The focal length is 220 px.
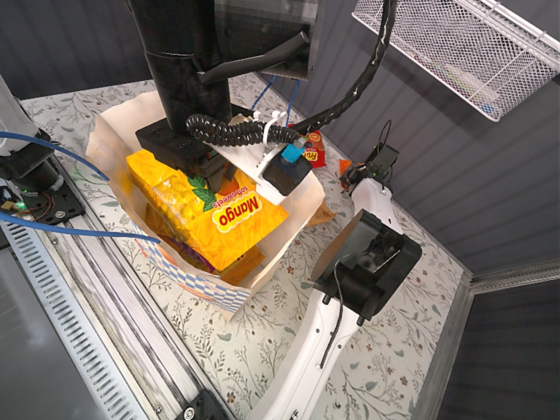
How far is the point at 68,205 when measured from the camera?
1.427ft

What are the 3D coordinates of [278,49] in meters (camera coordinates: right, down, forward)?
(-0.001, -0.092, 0.125)

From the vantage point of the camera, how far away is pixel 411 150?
671mm

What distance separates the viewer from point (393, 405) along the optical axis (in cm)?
43.6

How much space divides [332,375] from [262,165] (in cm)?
46.0

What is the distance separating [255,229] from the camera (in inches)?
11.10

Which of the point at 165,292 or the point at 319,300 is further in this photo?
the point at 165,292

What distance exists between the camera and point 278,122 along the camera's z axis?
30.83 inches

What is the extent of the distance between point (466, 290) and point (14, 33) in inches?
52.40

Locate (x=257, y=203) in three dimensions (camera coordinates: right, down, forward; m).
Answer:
(-0.030, -0.009, 0.288)

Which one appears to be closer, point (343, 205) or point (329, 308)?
point (329, 308)

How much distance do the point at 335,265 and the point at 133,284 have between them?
38.2 cm

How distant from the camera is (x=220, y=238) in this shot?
0.821 ft

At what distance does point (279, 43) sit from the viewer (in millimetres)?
128

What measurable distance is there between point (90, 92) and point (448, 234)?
115.8cm

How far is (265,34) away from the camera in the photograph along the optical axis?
0.126 meters

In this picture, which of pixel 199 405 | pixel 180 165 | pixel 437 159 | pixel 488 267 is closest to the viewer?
pixel 180 165
